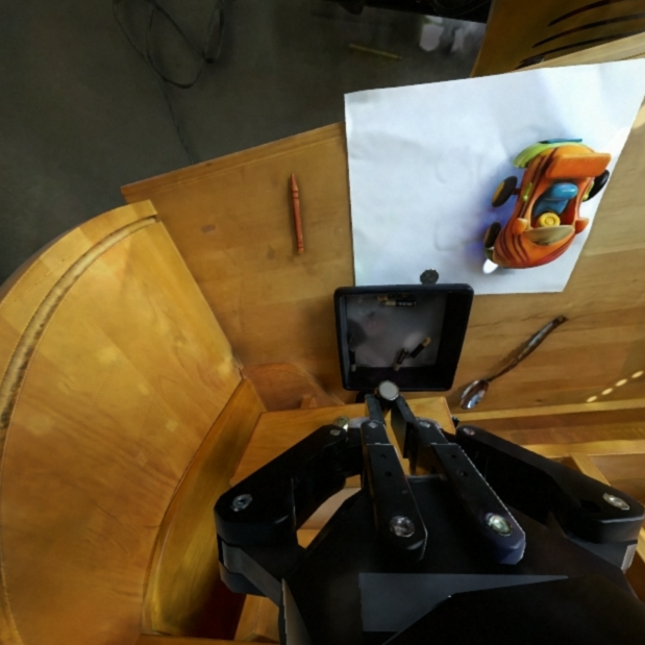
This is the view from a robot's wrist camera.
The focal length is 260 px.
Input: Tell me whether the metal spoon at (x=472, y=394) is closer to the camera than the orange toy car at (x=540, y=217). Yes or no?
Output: no
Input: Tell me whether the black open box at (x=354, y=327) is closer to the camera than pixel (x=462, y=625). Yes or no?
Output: no
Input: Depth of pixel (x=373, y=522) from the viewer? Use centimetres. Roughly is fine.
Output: Approximately 6 cm.
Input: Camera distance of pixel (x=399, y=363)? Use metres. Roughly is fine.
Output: Roughly 0.40 m from the viewpoint.
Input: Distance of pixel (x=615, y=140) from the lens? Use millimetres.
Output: The camera is 245 mm from pixel (x=615, y=140).
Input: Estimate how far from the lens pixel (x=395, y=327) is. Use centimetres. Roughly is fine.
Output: Approximately 38 cm.
